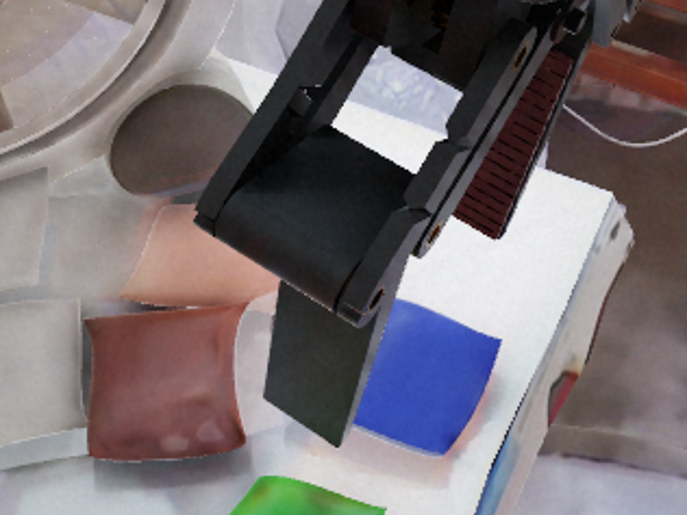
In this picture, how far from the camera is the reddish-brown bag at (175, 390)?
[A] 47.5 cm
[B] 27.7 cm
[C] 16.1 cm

[B] 27.7 cm

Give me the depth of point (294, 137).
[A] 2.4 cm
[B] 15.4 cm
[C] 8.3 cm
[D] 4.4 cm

[B] 15.4 cm

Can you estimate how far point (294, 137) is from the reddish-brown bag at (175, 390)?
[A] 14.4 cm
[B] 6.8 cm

[A] 14.4 cm

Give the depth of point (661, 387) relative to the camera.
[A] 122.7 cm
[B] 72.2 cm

[A] 122.7 cm

